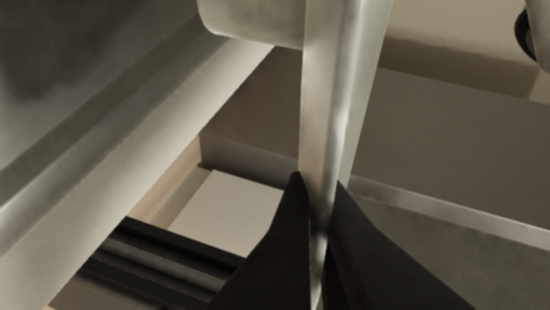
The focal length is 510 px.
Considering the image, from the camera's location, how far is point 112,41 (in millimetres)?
171

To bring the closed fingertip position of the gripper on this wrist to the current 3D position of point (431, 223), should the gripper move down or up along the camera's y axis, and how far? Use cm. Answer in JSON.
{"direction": "down", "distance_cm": 5.3}

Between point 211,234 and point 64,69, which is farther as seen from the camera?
point 211,234

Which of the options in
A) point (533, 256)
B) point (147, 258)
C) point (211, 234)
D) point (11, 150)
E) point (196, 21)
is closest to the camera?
point (11, 150)

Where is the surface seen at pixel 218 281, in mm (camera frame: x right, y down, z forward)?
(-61, 136, 554)

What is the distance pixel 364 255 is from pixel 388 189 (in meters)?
2.036

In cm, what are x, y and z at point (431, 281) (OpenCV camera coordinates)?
(2.4, 1.9, 7.9)

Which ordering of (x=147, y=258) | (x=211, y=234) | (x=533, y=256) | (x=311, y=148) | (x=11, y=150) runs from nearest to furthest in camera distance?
(x=311, y=148)
(x=11, y=150)
(x=533, y=256)
(x=147, y=258)
(x=211, y=234)

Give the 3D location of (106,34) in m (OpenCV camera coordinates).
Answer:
(-0.055, -0.039, 0.168)

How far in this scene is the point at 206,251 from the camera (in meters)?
0.584

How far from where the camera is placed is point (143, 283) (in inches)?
21.63

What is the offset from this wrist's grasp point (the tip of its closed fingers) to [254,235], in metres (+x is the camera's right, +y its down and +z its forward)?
(-0.090, 0.311, 1.907)

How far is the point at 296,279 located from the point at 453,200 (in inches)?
80.52

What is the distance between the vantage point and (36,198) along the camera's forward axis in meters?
0.153

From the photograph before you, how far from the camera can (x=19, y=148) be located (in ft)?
0.477

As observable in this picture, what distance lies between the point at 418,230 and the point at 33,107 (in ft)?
1.247

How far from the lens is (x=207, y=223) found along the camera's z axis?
6.839ft

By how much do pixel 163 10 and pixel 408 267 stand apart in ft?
0.486

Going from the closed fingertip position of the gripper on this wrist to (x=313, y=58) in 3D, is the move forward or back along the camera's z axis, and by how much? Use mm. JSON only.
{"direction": "back", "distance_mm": 41}

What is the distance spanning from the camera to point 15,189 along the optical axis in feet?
0.473

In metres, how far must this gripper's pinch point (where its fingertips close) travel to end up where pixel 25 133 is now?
0.083

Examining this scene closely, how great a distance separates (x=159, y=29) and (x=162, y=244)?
0.442m

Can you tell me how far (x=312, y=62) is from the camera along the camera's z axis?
9.3 centimetres

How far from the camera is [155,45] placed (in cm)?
19.6

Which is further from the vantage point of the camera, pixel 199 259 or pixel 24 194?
pixel 199 259

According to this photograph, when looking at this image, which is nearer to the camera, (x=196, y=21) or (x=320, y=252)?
(x=320, y=252)
